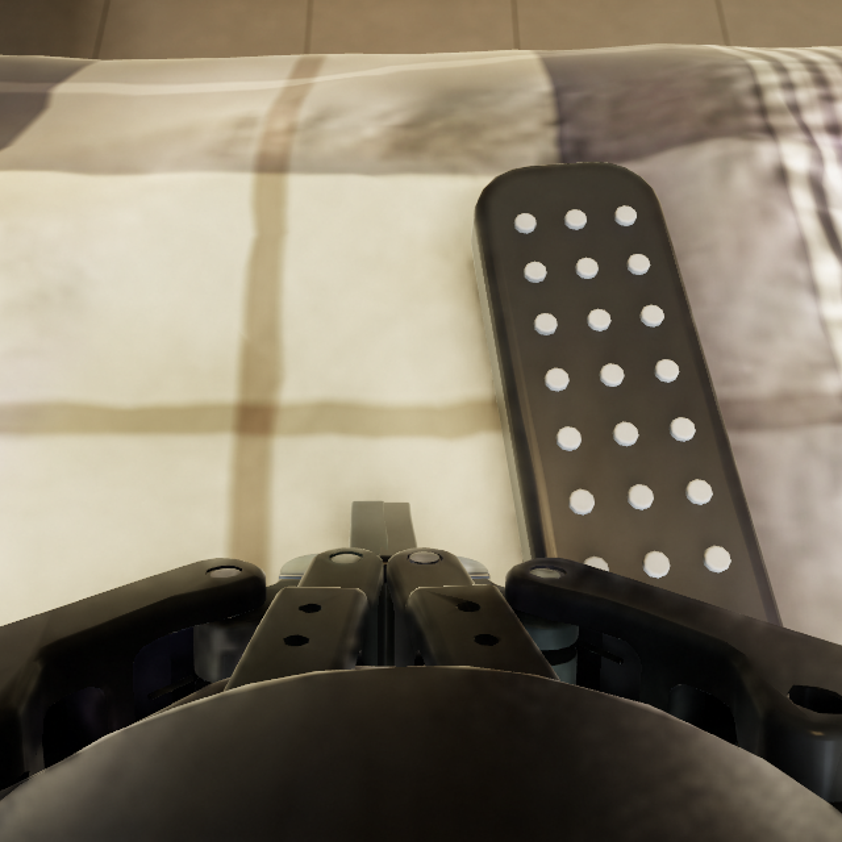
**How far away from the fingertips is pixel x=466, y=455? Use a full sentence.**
Distance from the claw tips to pixel x=466, y=455 is estimated at 3cm.

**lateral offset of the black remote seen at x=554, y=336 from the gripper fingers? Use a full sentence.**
The off-center distance of the black remote from the gripper centerline is 4cm right.

